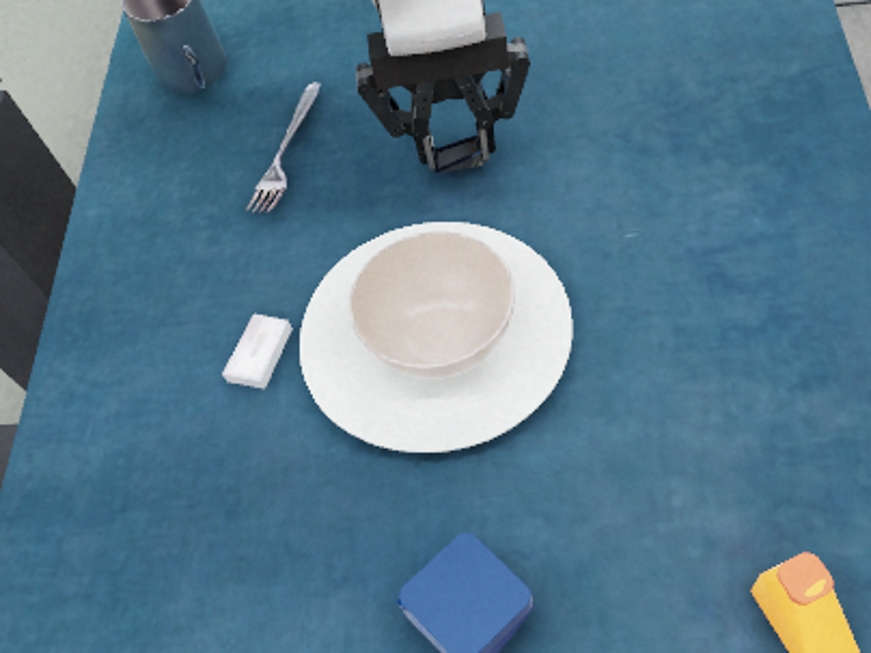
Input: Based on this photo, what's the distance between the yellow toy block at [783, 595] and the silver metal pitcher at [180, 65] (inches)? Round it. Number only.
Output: 27
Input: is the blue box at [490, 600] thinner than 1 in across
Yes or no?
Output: No
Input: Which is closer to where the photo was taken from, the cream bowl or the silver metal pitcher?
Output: cream bowl
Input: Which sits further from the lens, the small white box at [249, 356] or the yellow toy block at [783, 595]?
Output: small white box
